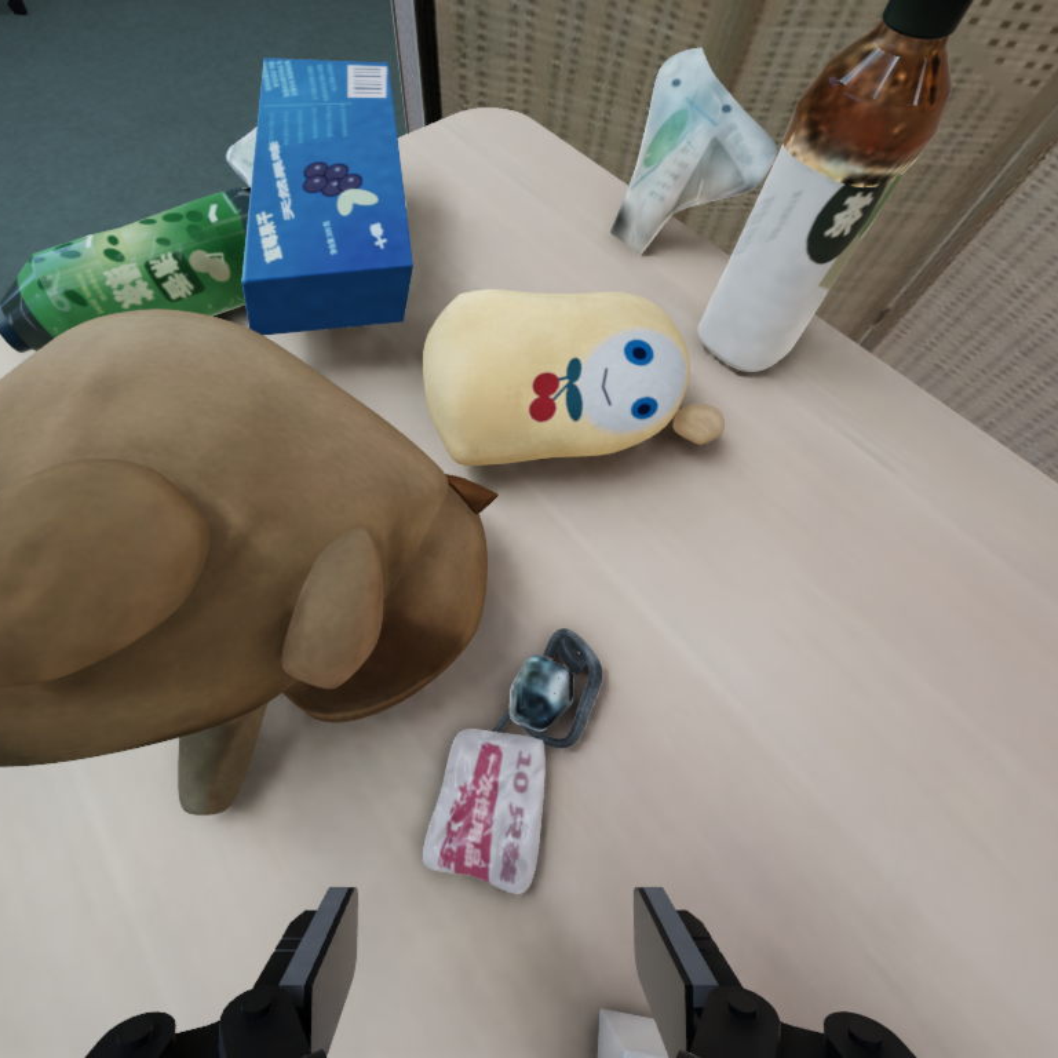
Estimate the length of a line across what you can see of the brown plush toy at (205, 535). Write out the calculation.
Actual size ≈ 15.3 cm
Edges: (50, 762), (318, 371)
Size in pixels = √((318 - 50)² + (762 - 371)²) = 474 px
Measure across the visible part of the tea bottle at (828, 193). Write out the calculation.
Actual size ≈ 6.3 cm
Edges: (776, 158), (872, 223)
Size in pixels = √((872 - 776)² + (223 - 158)²) = 116 px
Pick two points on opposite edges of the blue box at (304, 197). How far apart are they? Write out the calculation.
Actual size ≈ 9.3 cm
Edges: (250, 195), (405, 201)
Size in pixels = √((405 - 250)² + (201 - 195)²) = 155 px
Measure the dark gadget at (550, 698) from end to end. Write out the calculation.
Actual size ≈ 5.6 cm
Edges: (534, 738), (578, 635)
Size in pixels = √((578 - 534)² + (738 - 635)²) = 112 px
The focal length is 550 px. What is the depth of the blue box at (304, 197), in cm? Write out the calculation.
Depth = focal length × actual size / size in pixels = 550 × 9.3 / 155 = 33.0 cm
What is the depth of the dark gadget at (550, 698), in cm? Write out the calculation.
Depth = focal length × actual size / size in pixels = 550 × 5.6 / 112 = 27.5 cm
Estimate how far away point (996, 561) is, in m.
0.325
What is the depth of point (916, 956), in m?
0.241
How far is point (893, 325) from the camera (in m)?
1.120
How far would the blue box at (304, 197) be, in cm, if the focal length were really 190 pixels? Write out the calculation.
Depth = focal length × actual size / size in pixels = 190 × 9.3 / 155 = 11.4 cm
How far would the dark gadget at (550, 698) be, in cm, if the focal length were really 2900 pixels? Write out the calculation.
Depth = focal length × actual size / size in pixels = 2900 × 5.6 / 112 = 145.0 cm
